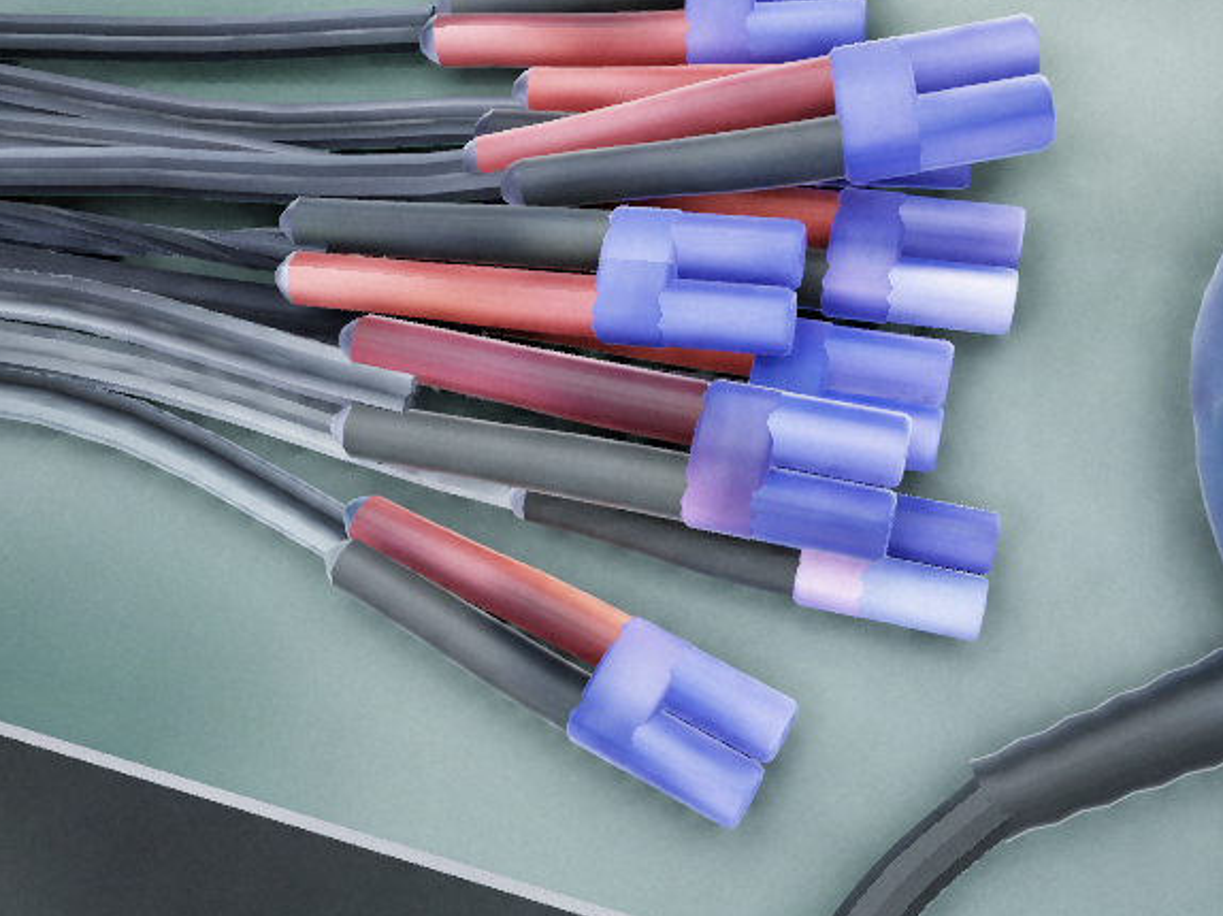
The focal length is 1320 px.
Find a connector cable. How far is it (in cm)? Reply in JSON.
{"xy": [797, 111], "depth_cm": 16.7}
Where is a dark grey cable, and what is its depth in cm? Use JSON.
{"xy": [273, 246], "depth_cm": 17.4}
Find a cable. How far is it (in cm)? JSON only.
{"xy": [41, 90], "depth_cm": 19.8}
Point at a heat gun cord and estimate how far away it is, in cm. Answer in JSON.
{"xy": [959, 831], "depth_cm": 14.2}
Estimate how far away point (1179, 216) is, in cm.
17.3
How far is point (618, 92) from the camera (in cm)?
18.0
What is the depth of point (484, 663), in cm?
16.1
